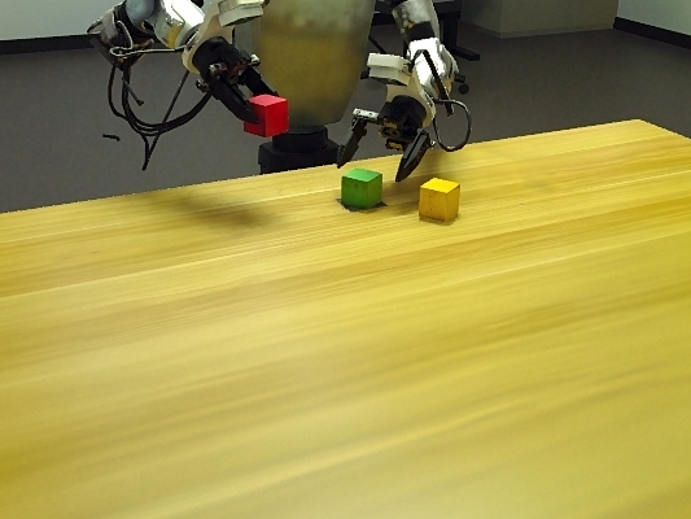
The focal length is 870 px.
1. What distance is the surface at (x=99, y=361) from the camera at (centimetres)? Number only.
79.6
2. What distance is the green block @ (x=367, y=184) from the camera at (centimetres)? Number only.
111.0
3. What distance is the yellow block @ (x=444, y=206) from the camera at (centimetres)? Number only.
108.6
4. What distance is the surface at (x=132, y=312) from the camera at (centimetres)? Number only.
87.9
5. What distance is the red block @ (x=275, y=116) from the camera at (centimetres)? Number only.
105.8
